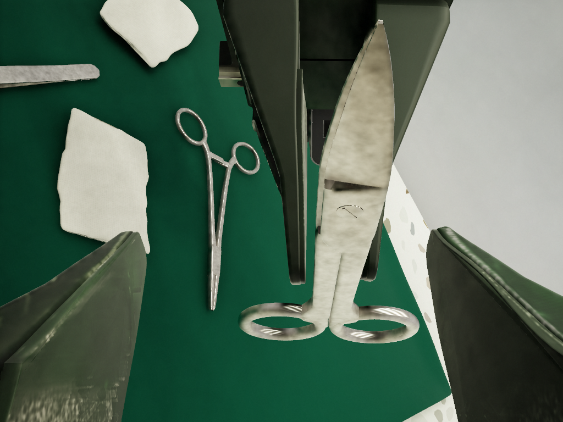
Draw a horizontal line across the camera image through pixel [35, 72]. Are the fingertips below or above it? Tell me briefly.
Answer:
In the camera image, the fingertips are below pixel [35, 72].
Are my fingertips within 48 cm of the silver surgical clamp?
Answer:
yes
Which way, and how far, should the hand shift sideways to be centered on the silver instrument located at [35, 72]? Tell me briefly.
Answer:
13.4 cm to the left, roughly.
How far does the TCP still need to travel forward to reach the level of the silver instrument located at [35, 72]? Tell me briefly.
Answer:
Roughly 17.4 cm ahead of the tips.
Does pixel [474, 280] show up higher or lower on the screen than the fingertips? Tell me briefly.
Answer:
In the picture, pixel [474, 280] appears lower than the fingertips.
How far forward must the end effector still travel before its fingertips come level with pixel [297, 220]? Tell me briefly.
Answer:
Around 0.8 cm forward.
